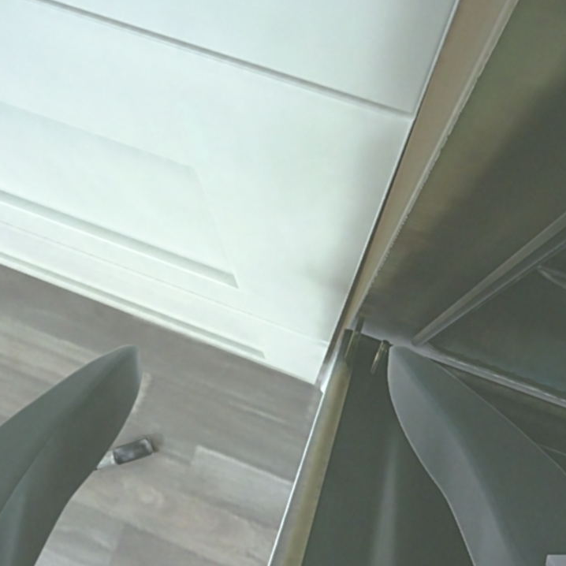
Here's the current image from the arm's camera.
How far away does the point at (553, 177) sit from the point where this was shot (cm)?
17.4 centimeters
closer one? the point at (222, 534) / the point at (120, 363)
the point at (120, 363)
what depth is the point at (270, 424) at
(in cm)
77.7 centimeters
So how far away from us is the point at (529, 408) in this picture (cm)?
43.3 centimeters
Say the depth of the point at (143, 411). (in cm)
78.4 centimeters
